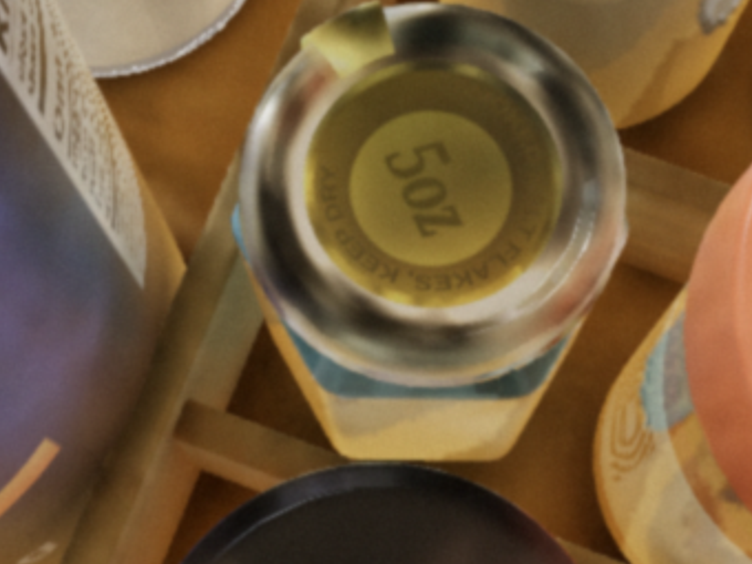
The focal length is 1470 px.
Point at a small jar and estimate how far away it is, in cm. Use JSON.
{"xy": [399, 189], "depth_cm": 17.5}
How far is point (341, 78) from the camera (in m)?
0.18
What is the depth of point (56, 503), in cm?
19.7
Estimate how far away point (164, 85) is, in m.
0.26
